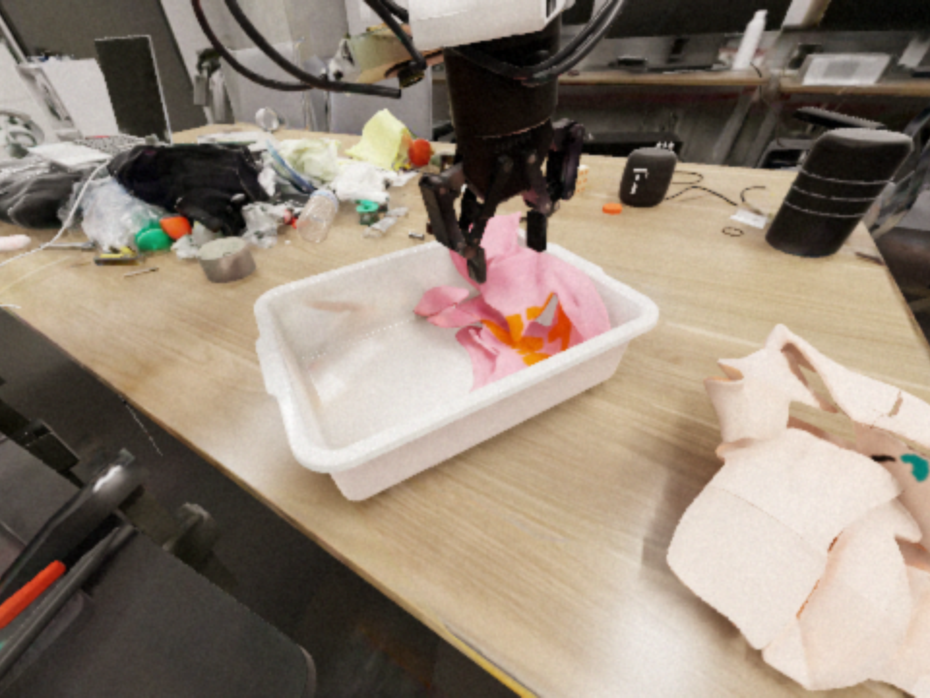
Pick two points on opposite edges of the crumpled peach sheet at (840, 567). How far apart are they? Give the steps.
Real size ≈ 20.8 cm
Edge pixels: (785, 674), (926, 401)
Size in pixels = √((926 − 785)² + (674 − 401)²) = 307 px
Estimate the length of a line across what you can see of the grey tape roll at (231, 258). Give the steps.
Real size ≈ 7.9 cm
Edge pixels: (203, 269), (249, 251)
Size in pixels = √((249 − 203)² + (269 − 251)²) = 49 px
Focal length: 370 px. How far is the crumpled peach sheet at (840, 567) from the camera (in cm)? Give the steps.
Depth = focal length × real size ÷ size in pixels = 370 × 20.8 ÷ 307 = 25.1 cm
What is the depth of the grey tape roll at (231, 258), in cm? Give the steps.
Depth = focal length × real size ÷ size in pixels = 370 × 7.9 ÷ 49 = 59.7 cm
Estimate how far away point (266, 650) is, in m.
0.216
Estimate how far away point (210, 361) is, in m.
0.485
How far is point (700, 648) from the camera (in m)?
0.241
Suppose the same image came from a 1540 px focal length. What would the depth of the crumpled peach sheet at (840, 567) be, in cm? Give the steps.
Depth = focal length × real size ÷ size in pixels = 1540 × 20.8 ÷ 307 = 104.3 cm
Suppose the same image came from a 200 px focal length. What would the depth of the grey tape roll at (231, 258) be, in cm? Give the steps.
Depth = focal length × real size ÷ size in pixels = 200 × 7.9 ÷ 49 = 32.2 cm
